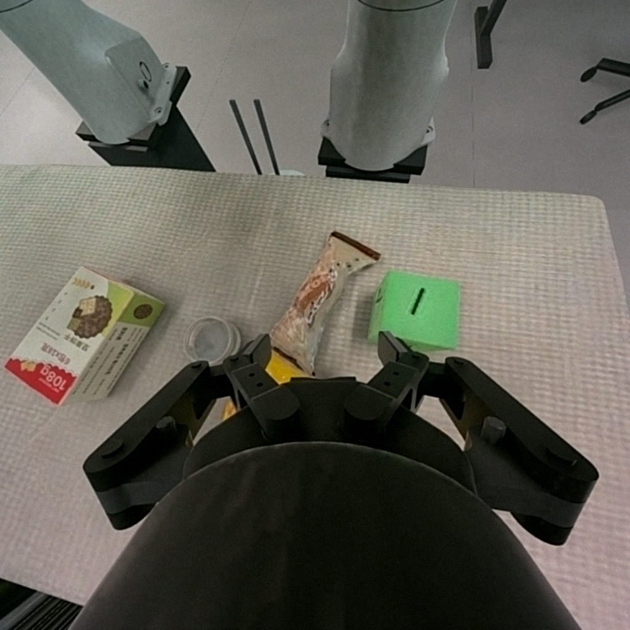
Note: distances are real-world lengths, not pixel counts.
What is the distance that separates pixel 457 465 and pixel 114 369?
371mm

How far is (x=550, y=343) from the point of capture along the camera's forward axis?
0.234 metres

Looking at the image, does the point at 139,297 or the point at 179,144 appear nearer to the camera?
the point at 139,297

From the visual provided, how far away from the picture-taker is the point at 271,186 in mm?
325

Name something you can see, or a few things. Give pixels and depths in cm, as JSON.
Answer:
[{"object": "cookie box", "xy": [68, 341], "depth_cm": 23.3}, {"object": "green cube", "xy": [428, 324], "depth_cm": 18.2}]

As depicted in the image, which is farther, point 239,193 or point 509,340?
point 239,193

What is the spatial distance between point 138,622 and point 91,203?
56.8cm

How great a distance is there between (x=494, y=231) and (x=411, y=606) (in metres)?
0.387

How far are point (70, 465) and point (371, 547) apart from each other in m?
0.433

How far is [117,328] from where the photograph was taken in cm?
23.9

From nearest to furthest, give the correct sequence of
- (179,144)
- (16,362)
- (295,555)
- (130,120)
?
(295,555), (16,362), (130,120), (179,144)

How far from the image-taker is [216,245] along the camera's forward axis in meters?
0.307

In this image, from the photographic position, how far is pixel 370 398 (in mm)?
62

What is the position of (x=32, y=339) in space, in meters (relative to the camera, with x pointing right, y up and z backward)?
(-0.352, -0.031, -0.238)

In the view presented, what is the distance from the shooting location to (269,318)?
0.271 meters

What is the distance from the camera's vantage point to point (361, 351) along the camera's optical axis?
251 mm

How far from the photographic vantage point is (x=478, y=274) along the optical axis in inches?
10.29

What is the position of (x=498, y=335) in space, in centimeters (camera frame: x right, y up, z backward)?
(23.3, -2.6, -24.1)
